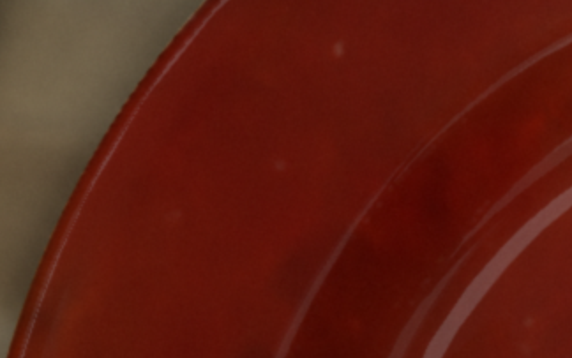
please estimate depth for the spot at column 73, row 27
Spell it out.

Six hundred eighty-four millimetres

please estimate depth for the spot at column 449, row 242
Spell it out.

Six hundred sixty-five millimetres

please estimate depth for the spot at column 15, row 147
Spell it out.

Six hundred seventy-eight millimetres

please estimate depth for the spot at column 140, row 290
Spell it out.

Six hundred forty-seven millimetres

